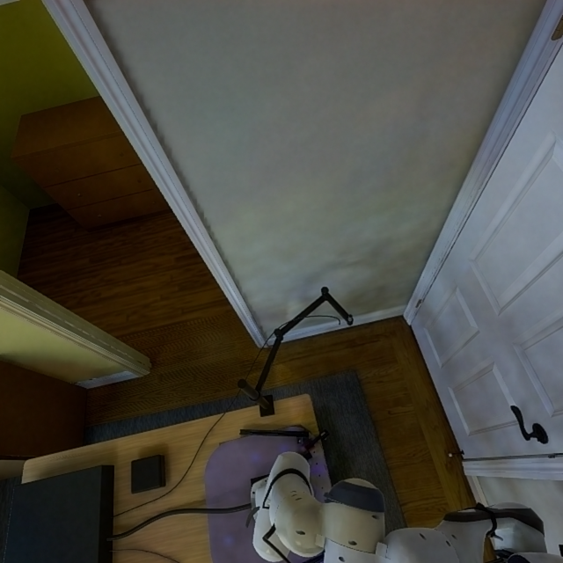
### Would you mind estimating how wide the small black box @ [144, 480] is?
Maybe 0.4 feet.

### From the camera, how far is the small black box @ [144, 480]?
Roughly 4.4 feet from the viewpoint.

